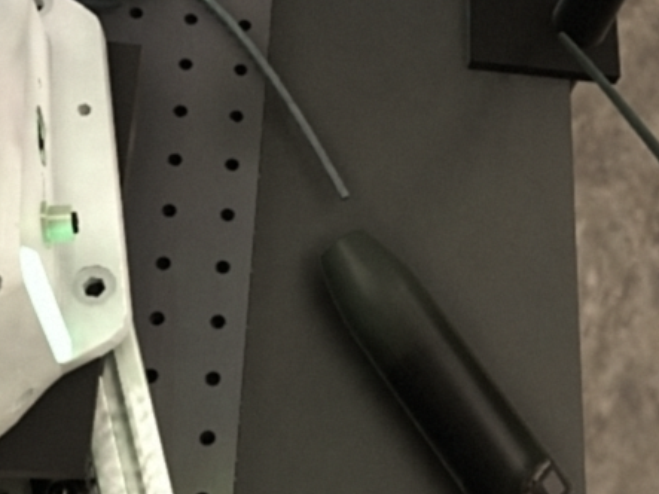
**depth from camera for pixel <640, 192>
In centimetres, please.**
143.4

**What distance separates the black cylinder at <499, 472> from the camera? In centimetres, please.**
42.7

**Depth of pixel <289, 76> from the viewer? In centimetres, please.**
53.1

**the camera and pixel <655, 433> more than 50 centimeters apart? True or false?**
true

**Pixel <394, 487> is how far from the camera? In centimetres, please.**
46.0

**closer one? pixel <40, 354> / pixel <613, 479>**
pixel <40, 354>

